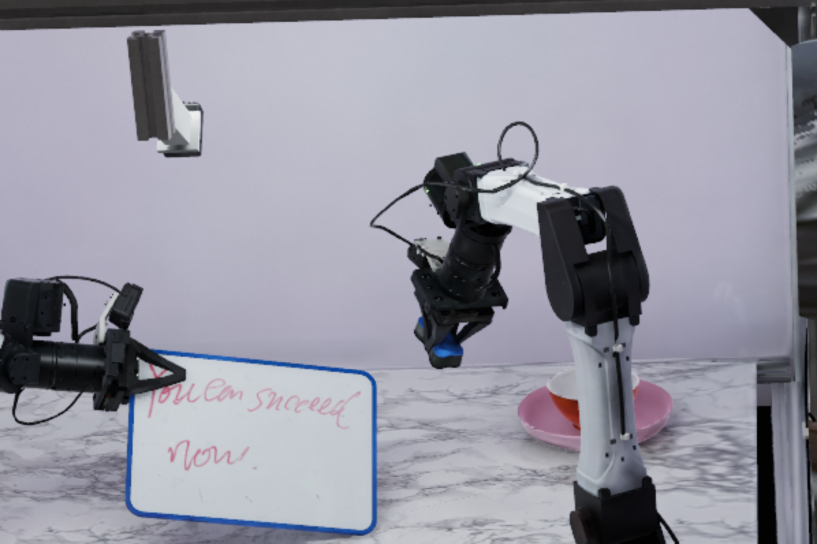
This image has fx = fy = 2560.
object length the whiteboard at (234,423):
1 foot
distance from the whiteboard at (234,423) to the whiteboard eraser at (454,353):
1 foot
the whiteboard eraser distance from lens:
10 feet
